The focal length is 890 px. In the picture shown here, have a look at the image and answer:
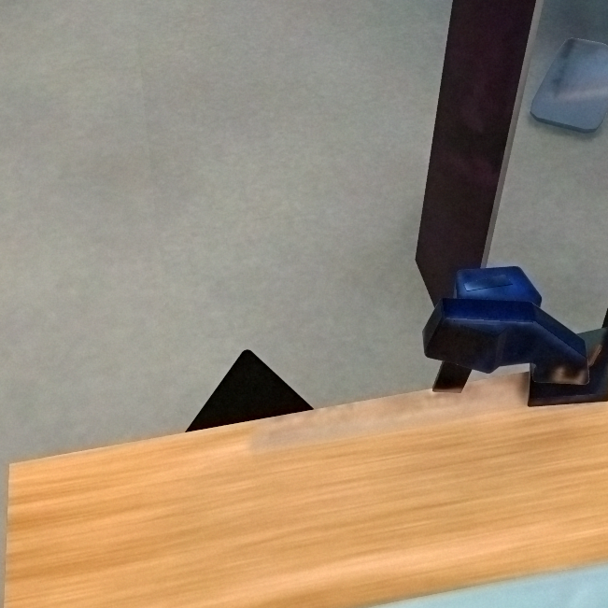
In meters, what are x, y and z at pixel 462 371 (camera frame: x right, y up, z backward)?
(0.094, -0.040, -0.526)

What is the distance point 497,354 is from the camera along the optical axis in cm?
49.8

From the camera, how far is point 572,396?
52.7cm

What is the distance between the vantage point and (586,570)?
37.3cm

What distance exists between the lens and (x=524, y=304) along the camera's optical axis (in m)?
0.49

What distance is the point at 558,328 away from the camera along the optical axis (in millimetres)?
497

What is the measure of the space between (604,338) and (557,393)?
57 millimetres

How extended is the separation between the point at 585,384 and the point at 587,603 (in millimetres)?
178

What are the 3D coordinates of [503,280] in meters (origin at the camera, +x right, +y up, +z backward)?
(0.115, 0.013, -0.509)

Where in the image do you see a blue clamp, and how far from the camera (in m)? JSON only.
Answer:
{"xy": [457, 334], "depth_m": 0.495}

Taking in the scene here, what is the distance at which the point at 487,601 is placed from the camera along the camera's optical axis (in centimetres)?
36.5

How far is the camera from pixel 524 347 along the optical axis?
49.8 centimetres

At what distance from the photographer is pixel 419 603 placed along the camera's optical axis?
0.37 meters
